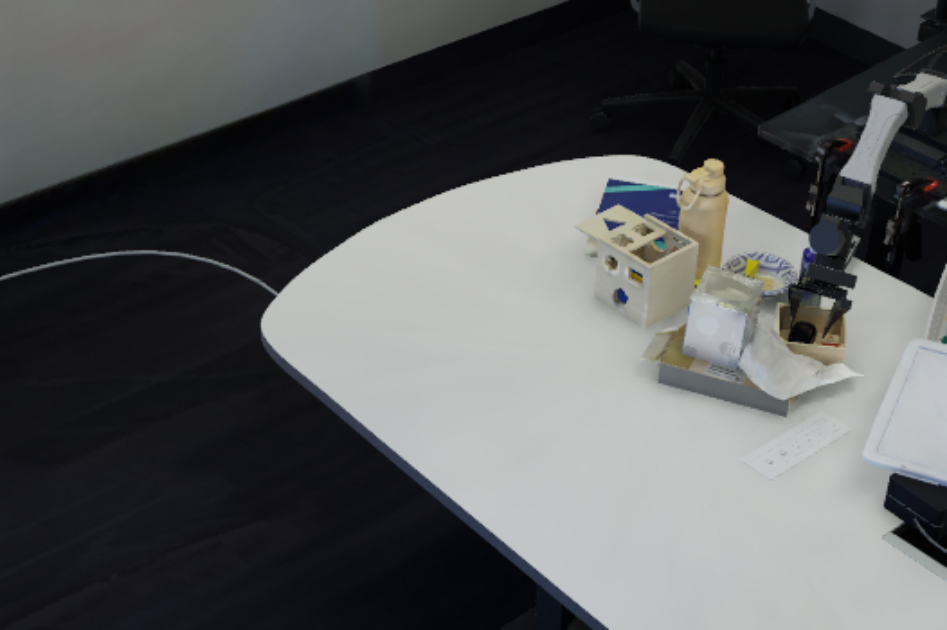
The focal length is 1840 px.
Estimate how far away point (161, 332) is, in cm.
472.8
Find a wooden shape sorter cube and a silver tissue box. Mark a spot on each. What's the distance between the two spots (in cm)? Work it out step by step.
Wooden shape sorter cube: pixel (668, 287), depth ~ 353.5 cm
Silver tissue box: pixel (735, 296), depth ~ 332.8 cm
Offset in the image plane ~ 11.5 cm
Depth offset = 353.5 - 332.8 = 20.7 cm
Total distance = sqrt(offset in the image plane**2 + depth offset**2) = sqrt(11.5**2 + 20.7**2) = 23.7 cm
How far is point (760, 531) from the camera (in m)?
3.099
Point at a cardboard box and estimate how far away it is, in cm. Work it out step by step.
Pixel: (697, 380)
Edges: (651, 341), (765, 412)
Apparent size = sqrt((765 - 651)**2 + (412 - 341)**2) = 134 px
True size ~ 25.9 cm
Depth = focal length * true size / apparent size = 1840 * 25.9 / 134 = 355.6 cm
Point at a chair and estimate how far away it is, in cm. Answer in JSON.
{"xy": [699, 20], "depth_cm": 519.4}
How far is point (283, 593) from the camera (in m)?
3.998
